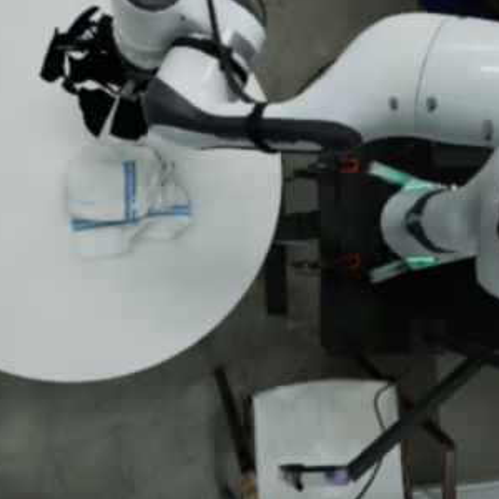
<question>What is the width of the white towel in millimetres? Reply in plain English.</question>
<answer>The white towel measures 242 mm across.</answer>
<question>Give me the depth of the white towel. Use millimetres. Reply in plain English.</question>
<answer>Seen from the camera, the white towel lies at a depth of 1158 mm.</answer>
